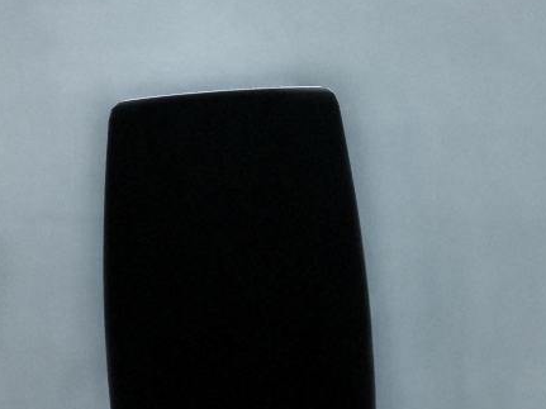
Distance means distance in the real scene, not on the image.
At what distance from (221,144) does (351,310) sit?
41 mm

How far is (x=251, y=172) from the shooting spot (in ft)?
0.409

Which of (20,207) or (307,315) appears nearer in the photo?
(307,315)

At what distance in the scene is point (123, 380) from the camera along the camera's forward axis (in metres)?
0.125

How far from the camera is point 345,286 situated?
12.6cm

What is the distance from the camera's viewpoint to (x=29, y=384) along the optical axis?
6.52 inches

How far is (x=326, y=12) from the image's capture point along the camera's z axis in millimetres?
163

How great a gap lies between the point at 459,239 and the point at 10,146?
0.388 ft

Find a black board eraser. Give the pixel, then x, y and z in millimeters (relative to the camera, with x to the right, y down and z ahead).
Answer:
(226, 332), at (-9, 24, 120)

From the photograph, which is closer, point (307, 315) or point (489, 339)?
point (307, 315)

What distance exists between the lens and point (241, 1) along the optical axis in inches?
6.36

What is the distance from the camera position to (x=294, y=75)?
16.4 centimetres

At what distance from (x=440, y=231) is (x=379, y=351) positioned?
35mm

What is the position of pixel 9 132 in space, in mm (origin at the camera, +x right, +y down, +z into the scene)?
(-69, -19, 160)

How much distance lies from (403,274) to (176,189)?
2.85 inches

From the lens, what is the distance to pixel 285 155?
0.416ft

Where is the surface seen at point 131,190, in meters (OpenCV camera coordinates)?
(-0.028, -0.003, 0.126)
